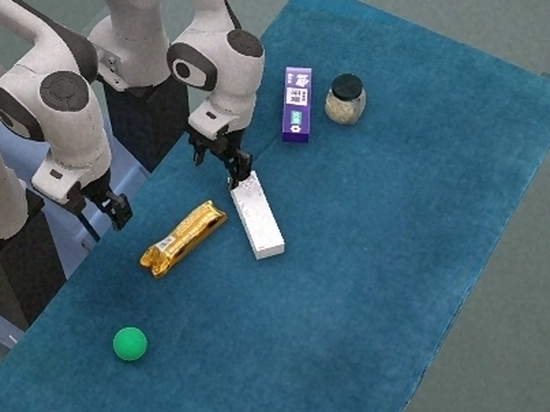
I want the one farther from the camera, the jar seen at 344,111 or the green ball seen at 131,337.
the jar
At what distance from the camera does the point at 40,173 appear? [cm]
approximately 148 centimeters
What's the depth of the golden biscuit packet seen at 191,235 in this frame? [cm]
approximately 197 centimeters
